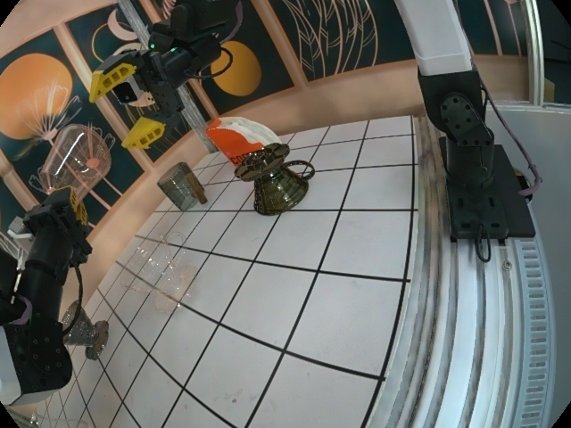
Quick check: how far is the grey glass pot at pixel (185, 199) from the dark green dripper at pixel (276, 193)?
27.2 cm.

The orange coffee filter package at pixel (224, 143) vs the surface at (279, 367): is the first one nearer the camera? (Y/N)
N.

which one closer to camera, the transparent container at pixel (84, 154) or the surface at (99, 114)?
The transparent container at pixel (84, 154).

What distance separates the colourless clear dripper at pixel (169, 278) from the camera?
30.2 cm.

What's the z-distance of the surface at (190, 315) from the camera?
29.6 cm.

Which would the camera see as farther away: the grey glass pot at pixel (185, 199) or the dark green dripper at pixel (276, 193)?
The grey glass pot.

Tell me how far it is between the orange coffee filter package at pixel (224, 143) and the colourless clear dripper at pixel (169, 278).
35.2 cm.

